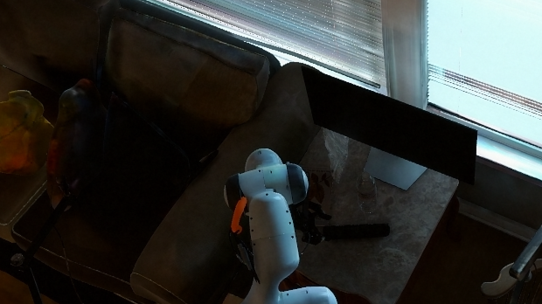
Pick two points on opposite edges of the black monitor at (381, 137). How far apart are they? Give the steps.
Real size ≈ 60.8 cm
Edge pixels: (311, 111), (475, 172)
Size in the image = √((475 − 311)² + (172 − 111)²) = 175 px
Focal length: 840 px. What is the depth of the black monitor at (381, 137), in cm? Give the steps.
Depth = focal length × real size / size in the image = 840 × 60.8 / 175 = 291.8 cm
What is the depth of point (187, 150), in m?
3.10
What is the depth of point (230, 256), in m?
2.73
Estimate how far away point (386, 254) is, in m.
2.78
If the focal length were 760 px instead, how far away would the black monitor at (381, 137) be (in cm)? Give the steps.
Depth = focal length × real size / size in the image = 760 × 60.8 / 175 = 264.0 cm
